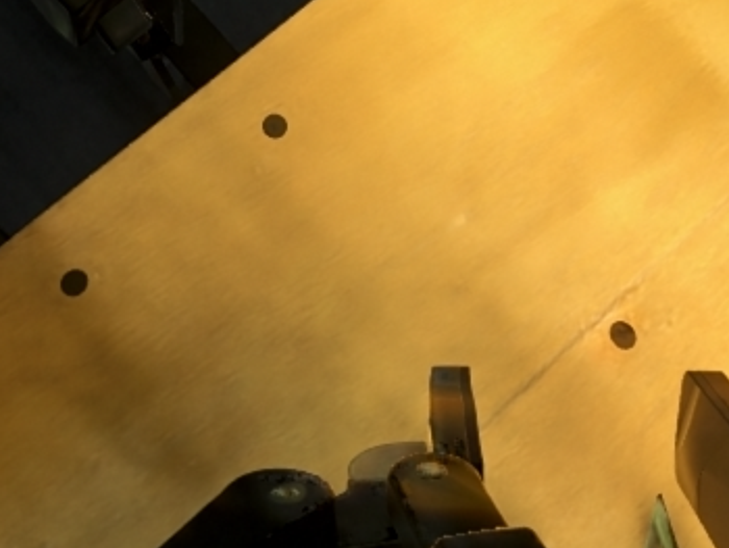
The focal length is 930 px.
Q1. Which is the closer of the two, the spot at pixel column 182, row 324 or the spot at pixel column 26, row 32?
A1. It looks like the spot at pixel column 182, row 324 is nearer.

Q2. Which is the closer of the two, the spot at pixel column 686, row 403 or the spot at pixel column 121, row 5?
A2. It looks like the spot at pixel column 686, row 403 is nearer.

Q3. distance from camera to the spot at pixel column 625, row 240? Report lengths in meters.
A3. Estimated at 0.301m.

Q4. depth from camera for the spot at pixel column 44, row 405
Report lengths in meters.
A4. It's 0.291m away.

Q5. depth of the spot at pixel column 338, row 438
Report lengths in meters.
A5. 0.290m from the camera.

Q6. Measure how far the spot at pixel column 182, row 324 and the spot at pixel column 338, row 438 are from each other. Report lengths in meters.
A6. approx 0.061m

